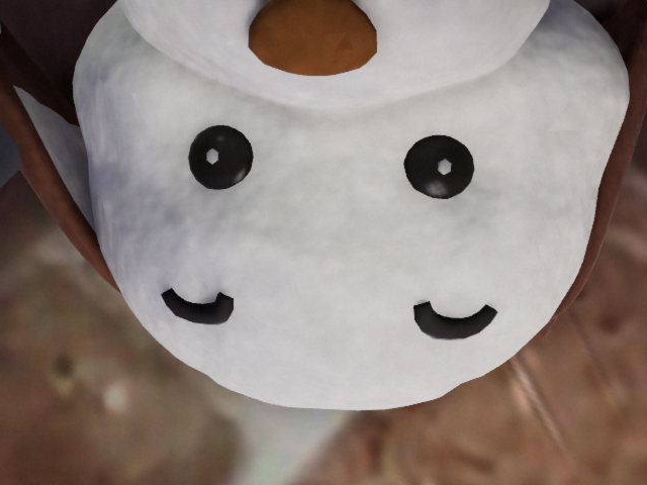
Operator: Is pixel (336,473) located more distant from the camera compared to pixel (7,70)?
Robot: yep
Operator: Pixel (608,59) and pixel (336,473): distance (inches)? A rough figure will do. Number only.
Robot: 3
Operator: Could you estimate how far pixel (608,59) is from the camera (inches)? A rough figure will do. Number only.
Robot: 4
